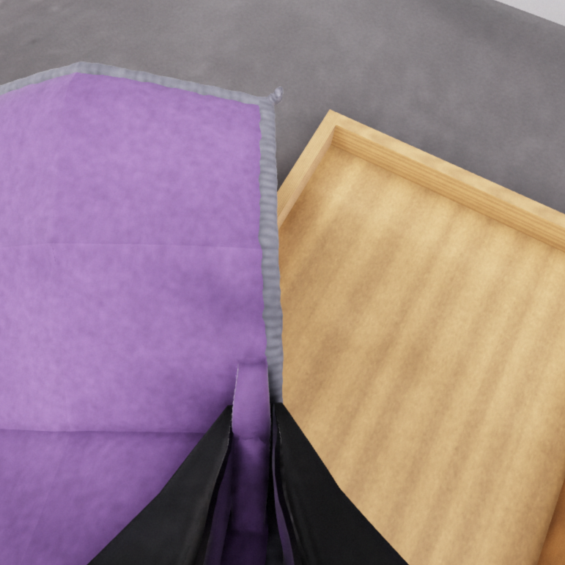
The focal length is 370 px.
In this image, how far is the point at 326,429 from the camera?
183 millimetres

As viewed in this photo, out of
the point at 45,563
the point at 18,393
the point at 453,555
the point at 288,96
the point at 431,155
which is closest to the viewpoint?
the point at 45,563

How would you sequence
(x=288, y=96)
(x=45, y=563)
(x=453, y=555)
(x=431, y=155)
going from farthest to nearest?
(x=288, y=96) → (x=431, y=155) → (x=453, y=555) → (x=45, y=563)

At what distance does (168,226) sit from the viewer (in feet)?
0.32

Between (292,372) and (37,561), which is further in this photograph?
(292,372)

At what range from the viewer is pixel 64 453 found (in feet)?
0.33

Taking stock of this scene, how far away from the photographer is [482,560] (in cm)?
16.7

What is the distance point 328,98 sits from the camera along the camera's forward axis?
261 millimetres

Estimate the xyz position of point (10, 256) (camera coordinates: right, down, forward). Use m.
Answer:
(-0.081, -0.008, 0.105)

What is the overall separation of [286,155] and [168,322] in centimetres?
17.7

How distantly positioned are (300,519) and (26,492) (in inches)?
3.17

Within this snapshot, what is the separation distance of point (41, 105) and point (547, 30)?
0.34 meters

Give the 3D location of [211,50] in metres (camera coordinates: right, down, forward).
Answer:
(-0.052, -0.164, 0.271)

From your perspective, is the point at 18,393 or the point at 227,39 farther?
the point at 227,39

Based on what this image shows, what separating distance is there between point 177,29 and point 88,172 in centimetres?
23.4

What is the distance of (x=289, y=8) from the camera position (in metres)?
0.29

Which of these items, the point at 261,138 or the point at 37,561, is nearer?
the point at 37,561

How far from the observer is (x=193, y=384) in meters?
0.10

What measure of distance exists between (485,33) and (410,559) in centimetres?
33.9

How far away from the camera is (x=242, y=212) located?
10.2 centimetres

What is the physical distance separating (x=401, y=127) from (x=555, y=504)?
228mm

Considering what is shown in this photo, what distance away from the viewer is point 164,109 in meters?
0.11

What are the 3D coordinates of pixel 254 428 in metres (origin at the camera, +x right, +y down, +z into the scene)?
(-0.007, 0.036, 0.090)
